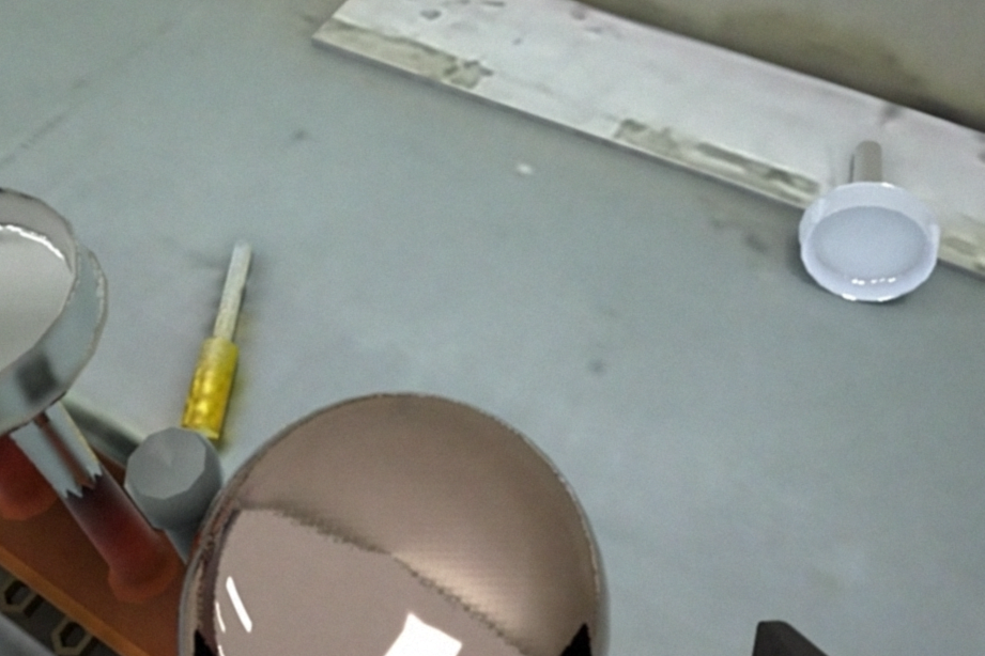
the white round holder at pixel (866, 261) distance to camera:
0.382 metres.
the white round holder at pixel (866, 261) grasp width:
0.053 metres.
